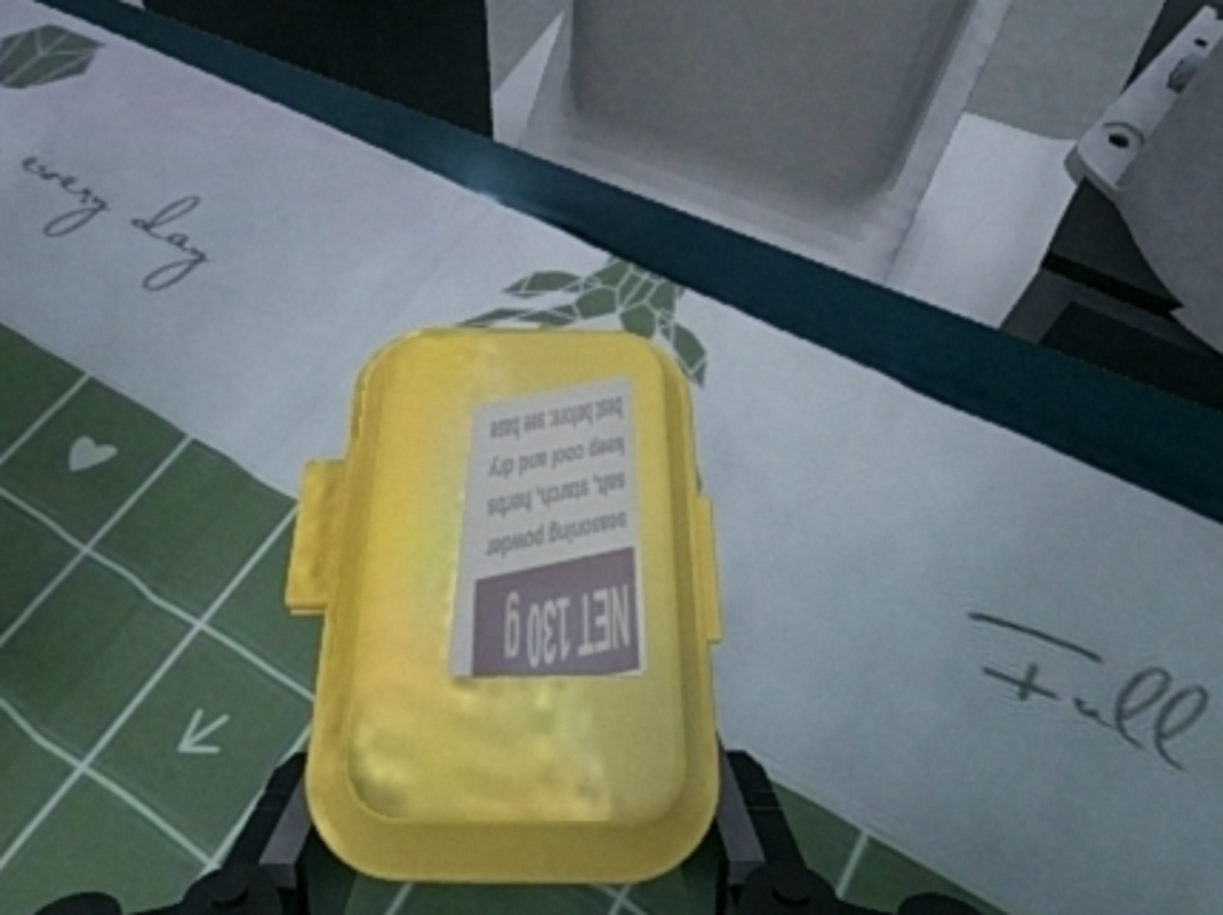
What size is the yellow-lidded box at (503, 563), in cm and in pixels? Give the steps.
True size ≈ 8.4 cm
Endpoints: (503, 327), (503, 883)
Apparent size = 883 - 327 = 556 px
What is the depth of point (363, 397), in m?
0.157
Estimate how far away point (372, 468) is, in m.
0.144
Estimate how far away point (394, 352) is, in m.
0.153
